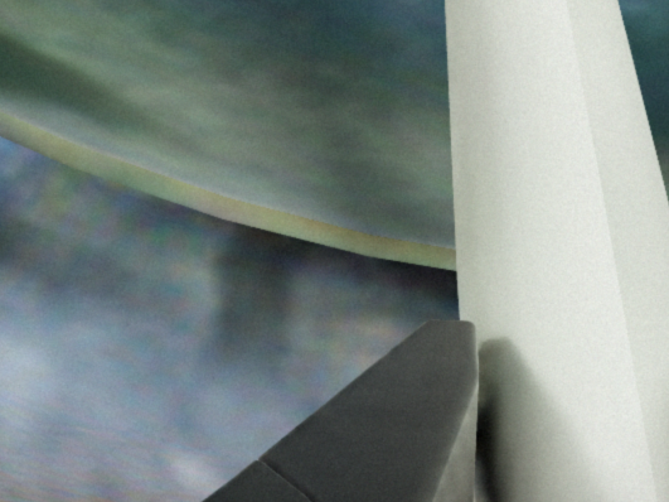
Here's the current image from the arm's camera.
the spot at pixel column 223, row 461 compared to the spot at pixel column 481, row 434, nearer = spot at pixel column 481, row 434
the spot at pixel column 440, row 459 compared to the spot at pixel column 520, row 313, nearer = spot at pixel column 440, row 459
the spot at pixel column 134, row 327 compared to the spot at pixel column 491, row 344, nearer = spot at pixel column 491, row 344
the spot at pixel column 437, row 265 camera range (inches) = 6.7
range the spot at pixel column 134, row 327 to the spot at pixel column 491, row 344 (inches) = 4.6
straight-line distance the spot at pixel column 437, row 265 to the spot at pixel column 481, row 434 (inches) = 2.5
